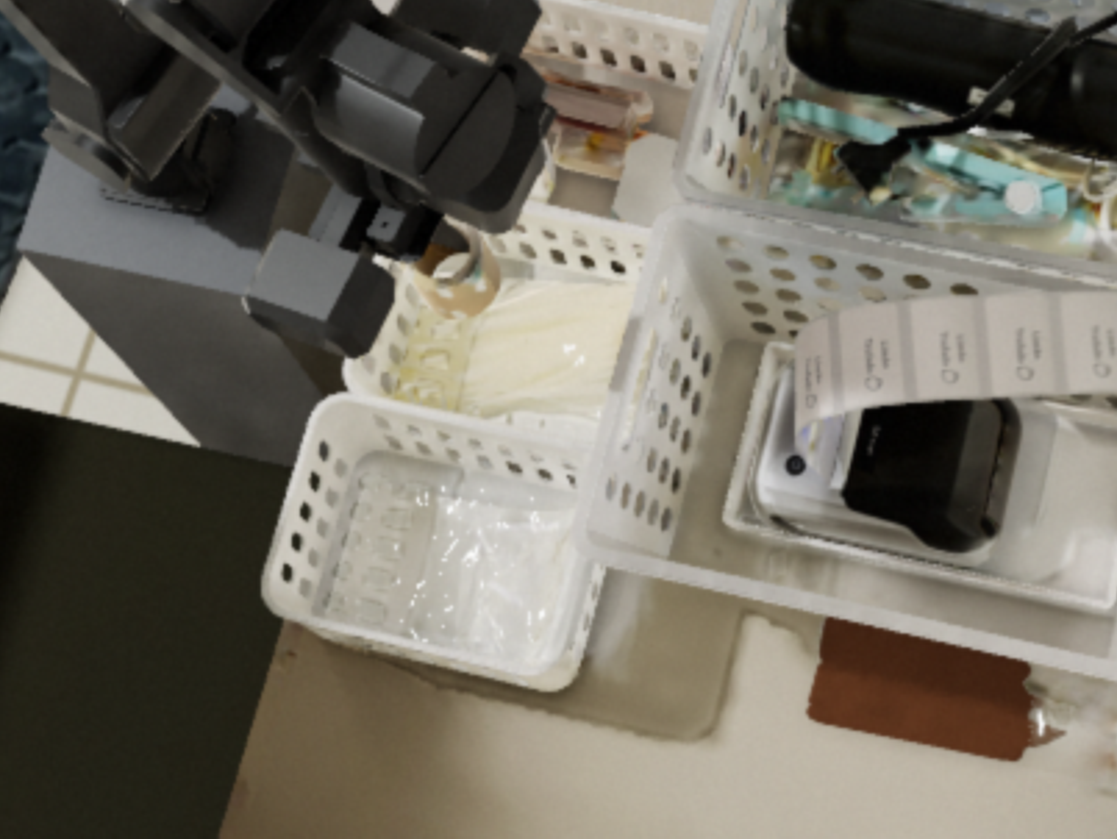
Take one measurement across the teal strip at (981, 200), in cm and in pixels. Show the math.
True size ≈ 3.5 cm
Edges: (980, 224), (983, 158)
Size in the image = √((983 - 980)² + (224 - 158)²) = 66 px
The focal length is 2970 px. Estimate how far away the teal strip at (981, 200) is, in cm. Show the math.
Distance = focal length × true size / size in the image = 2970 × 3.5 / 66 = 157.5 cm
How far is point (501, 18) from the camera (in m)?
1.317
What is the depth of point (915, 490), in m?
1.497
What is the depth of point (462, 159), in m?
1.190
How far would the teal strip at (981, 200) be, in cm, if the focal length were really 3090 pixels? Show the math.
Distance = focal length × true size / size in the image = 3090 × 3.5 / 66 = 163.9 cm
